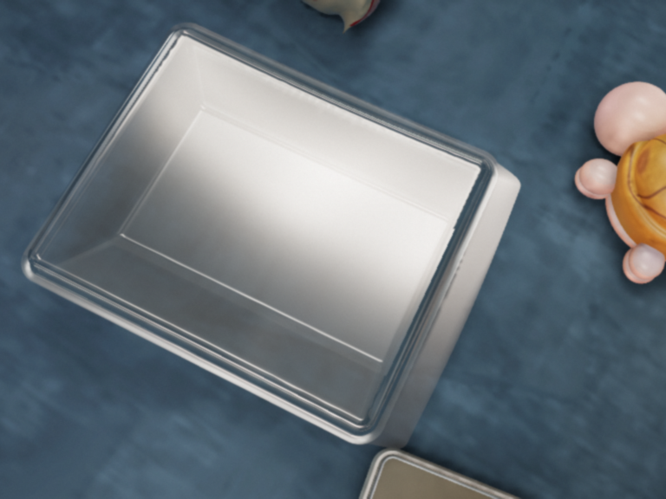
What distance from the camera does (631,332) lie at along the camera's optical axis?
300mm

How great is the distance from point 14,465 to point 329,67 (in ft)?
0.663

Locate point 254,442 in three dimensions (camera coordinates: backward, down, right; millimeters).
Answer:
(-280, 70, -29)

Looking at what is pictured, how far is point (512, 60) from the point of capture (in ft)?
1.117

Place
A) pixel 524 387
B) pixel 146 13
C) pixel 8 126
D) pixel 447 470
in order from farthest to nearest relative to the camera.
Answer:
pixel 146 13 > pixel 8 126 > pixel 524 387 > pixel 447 470

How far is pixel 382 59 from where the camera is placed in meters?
0.338

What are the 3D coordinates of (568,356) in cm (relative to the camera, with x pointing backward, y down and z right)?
(-29.6, 4.1, 9.0)

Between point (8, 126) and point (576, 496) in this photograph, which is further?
point (8, 126)

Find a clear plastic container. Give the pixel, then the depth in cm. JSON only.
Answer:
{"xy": [235, 145], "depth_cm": 28.6}

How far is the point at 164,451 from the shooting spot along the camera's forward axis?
27.7 centimetres

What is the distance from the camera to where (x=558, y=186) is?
320mm

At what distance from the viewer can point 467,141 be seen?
1.068 ft

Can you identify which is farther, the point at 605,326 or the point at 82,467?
the point at 605,326

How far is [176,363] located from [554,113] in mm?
189

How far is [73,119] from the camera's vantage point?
1.055ft

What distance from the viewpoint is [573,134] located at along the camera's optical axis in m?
0.329

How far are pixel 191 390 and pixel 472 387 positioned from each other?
0.344 feet

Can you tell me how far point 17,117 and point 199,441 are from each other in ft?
0.511
